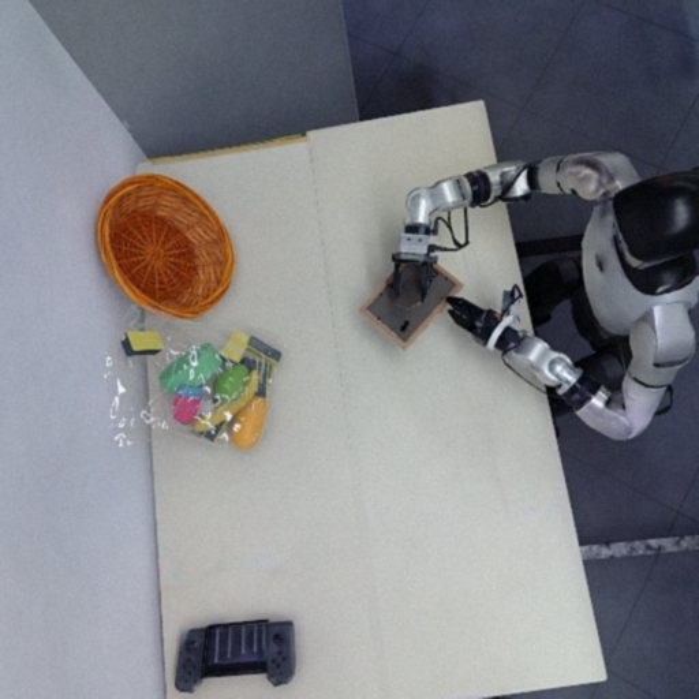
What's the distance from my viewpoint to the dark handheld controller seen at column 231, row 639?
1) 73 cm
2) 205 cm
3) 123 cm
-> 3
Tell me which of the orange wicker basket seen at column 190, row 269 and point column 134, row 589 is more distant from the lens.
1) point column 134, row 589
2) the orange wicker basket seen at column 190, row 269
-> 2
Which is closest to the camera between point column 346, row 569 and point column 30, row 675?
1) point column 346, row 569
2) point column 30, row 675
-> 2
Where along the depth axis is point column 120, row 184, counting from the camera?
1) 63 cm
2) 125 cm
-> 2
